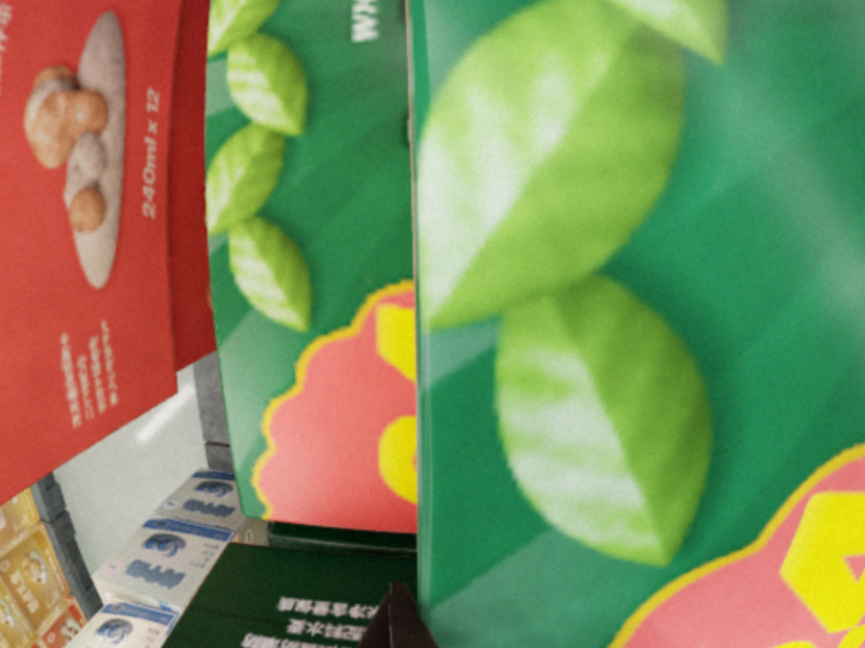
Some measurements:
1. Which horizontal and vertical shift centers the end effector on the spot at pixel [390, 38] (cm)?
left by 0.4 cm; up by 16.6 cm
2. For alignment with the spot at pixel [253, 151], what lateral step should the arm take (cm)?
left by 6.2 cm
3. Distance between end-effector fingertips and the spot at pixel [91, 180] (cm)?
~27.4 cm
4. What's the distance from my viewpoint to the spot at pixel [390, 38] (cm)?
~16.3 cm
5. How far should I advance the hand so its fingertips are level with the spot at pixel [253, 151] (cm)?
~11.1 cm
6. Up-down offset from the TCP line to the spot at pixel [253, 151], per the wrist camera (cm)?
up by 12.1 cm
